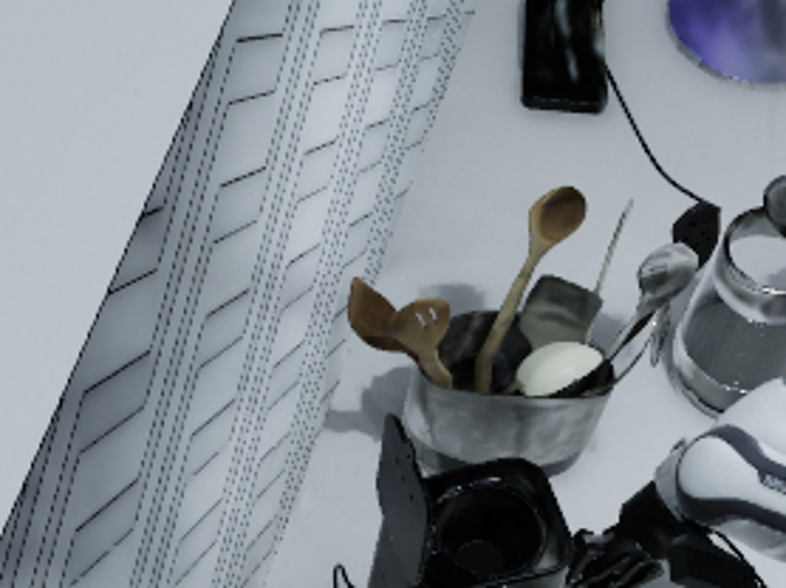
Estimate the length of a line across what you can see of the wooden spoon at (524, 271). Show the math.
True span ~ 21.8 cm
Opposite edges: (475, 361), (572, 187)
Span in the image = sqrt((572 - 475)**2 + (361 - 187)**2) = 199 px
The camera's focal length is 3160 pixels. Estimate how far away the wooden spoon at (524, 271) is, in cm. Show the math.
Depth = focal length * true span / span in the image = 3160 * 21.8 / 199 = 346.2 cm
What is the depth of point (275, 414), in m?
2.935
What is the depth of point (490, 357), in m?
3.380
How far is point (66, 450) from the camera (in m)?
1.848
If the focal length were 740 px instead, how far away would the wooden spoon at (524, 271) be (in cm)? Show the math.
Depth = focal length * true span / span in the image = 740 * 21.8 / 199 = 81.1 cm
